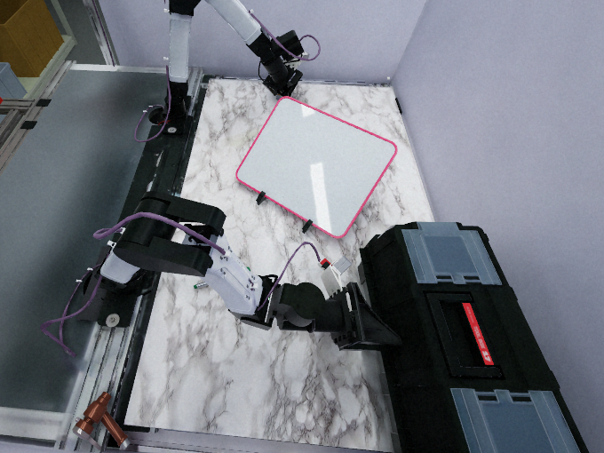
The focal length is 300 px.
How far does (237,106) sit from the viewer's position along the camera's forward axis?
3.360 feet

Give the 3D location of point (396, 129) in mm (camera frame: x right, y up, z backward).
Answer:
(296, 341, -1078)

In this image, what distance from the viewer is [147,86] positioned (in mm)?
1004

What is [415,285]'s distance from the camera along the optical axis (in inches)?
22.29

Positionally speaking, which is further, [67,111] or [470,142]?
[67,111]

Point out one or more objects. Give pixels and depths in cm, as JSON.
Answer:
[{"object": "copper-colored hardware", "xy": [92, 414], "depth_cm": 50.4}, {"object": "whiteboard", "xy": [297, 146], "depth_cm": 81.8}, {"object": "black toolbox", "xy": [444, 409], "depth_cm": 48.7}]

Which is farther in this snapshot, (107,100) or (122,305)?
(107,100)

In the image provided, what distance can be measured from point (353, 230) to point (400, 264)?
26.3 centimetres

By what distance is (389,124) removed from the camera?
1085 millimetres

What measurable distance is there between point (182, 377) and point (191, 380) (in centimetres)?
1.9

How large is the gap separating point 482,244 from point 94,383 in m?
0.803

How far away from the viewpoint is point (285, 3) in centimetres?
95.1

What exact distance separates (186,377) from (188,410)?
5.8 centimetres

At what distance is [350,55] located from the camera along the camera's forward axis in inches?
44.63

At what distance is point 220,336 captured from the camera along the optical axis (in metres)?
0.651

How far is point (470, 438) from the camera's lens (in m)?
0.472

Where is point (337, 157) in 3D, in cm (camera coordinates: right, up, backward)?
(7.5, 18.7, -80.3)

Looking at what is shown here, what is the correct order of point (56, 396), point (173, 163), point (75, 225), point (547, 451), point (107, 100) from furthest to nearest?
point (107, 100) → point (173, 163) → point (75, 225) → point (56, 396) → point (547, 451)
